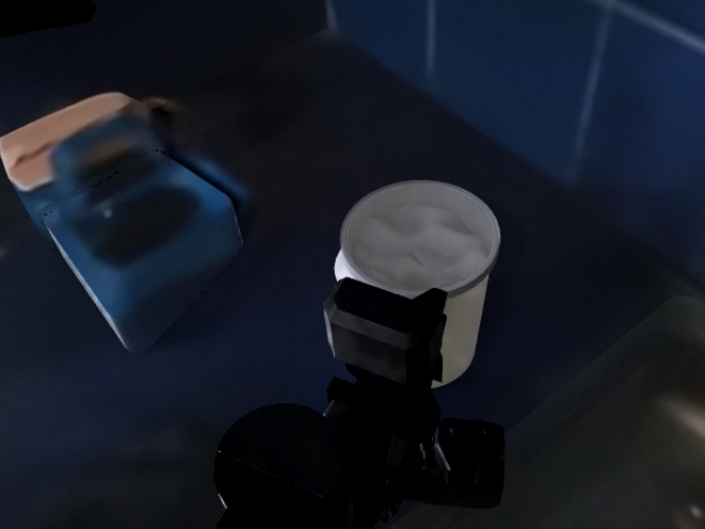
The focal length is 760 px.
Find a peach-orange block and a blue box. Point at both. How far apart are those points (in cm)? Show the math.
Peach-orange block: at (59, 156), depth ≈ 68.8 cm
Blue box: at (179, 222), depth ≈ 68.6 cm
Offset across the image ≈ 12.5 cm
Depth offset = 68.8 - 68.6 = 0.2 cm
Straight-line distance = √(offset across the image² + depth offset²) = √(12.5² + 0.2²) = 12.5 cm
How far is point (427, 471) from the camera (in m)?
0.42
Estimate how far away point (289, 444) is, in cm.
33.8
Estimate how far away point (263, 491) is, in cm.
32.6
